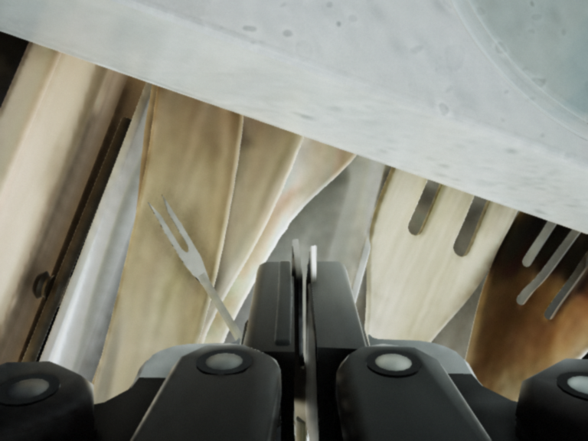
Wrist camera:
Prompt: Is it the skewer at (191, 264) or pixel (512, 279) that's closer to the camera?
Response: skewer at (191, 264)

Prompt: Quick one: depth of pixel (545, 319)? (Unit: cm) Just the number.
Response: 24.5

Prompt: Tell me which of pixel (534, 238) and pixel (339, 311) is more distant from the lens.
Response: pixel (534, 238)

